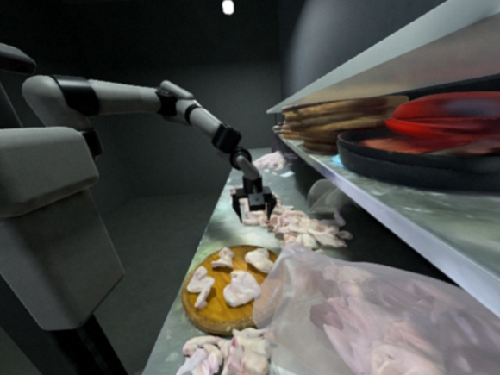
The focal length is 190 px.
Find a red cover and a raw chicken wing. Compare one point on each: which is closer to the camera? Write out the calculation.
Red cover: pixel (485, 105), depth ~ 28.1 cm
Raw chicken wing: pixel (240, 281), depth ~ 49.7 cm
Compare the depths: 28.1 < 49.7
Closer to the camera: red cover
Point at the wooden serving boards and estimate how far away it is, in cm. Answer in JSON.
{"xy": [306, 109], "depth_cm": 49.5}
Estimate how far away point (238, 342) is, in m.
0.362
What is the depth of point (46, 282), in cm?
36.9
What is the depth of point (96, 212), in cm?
47.6
